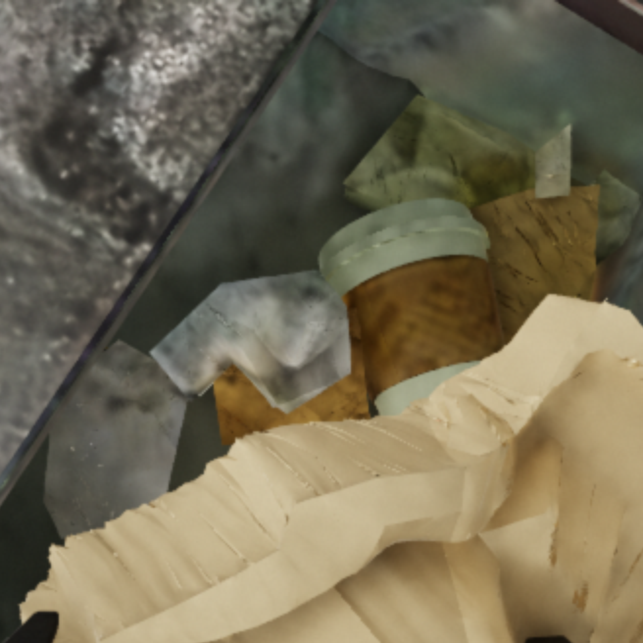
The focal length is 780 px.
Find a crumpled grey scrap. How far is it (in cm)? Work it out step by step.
Position in the image: (244, 324)
Opposite edges: (157, 362), (348, 334)
Size in pixels = √((348 - 157)² + (362 - 334)²) = 193 px
Real size ≈ 8.8 cm
Distance = focal length · real size / size in pixels = 780 · 8.8 / 193 = 35.6 cm
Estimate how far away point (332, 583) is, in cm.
8.6
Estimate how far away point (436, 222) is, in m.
0.379
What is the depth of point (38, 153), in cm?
16.5
